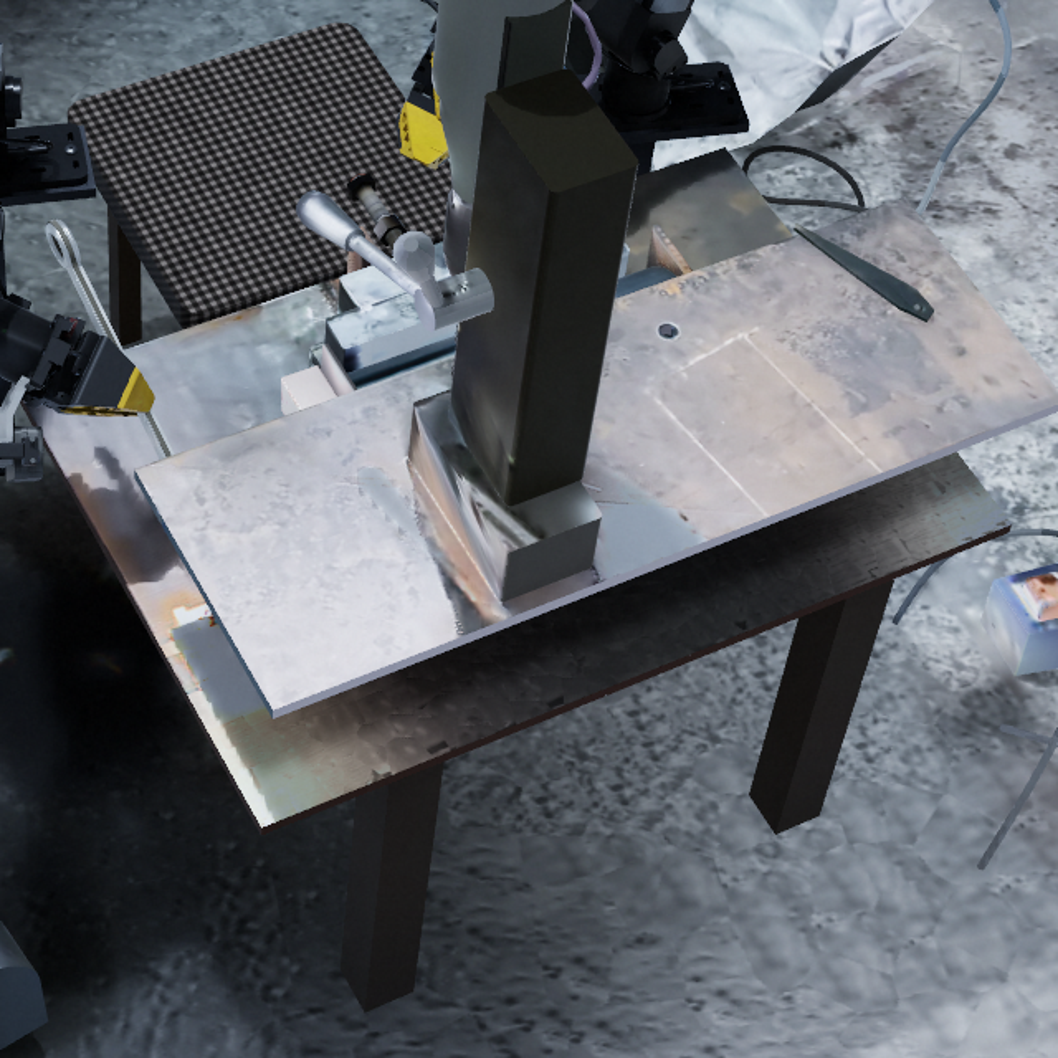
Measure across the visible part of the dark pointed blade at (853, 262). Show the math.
Real span ≈ 14.4 cm
Edge pixels: (795, 224), (932, 315)
Apparent span = √((932 - 795)² + (315 - 224)²) = 164 px
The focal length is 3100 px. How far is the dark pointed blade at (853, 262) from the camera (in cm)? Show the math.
Depth = focal length × real span / apparent span = 3100 × 14.4 / 164 = 272.2 cm
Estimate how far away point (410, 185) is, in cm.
299.0
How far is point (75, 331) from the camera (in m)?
2.42
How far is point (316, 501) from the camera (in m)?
2.40
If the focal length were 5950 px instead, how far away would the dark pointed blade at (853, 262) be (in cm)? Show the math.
Depth = focal length × real span / apparent span = 5950 × 14.4 / 164 = 522.4 cm
